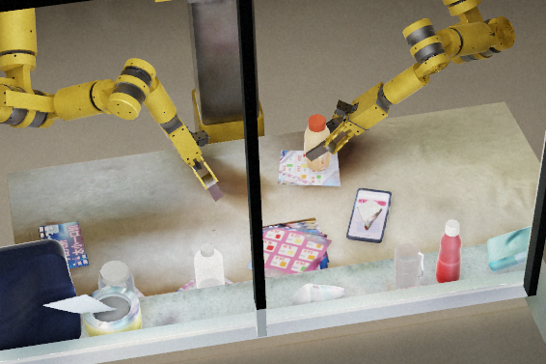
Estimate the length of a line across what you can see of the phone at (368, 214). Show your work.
Actual span ~ 7.8 cm
Opposite edges: (352, 211), (386, 219)
Span in pixels = sqrt((386 - 352)**2 + (219 - 211)**2) = 35 px
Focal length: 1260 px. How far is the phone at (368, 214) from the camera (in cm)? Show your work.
Distance from the camera = focal length * actual span / span in pixels = 1260 * 7.8 / 35 = 280.8 cm
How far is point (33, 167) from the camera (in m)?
4.089
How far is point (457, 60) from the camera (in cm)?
288.0
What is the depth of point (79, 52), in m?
4.536
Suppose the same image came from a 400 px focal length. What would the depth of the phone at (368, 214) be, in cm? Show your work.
Distance from the camera = focal length * actual span / span in pixels = 400 * 7.8 / 35 = 89.1 cm
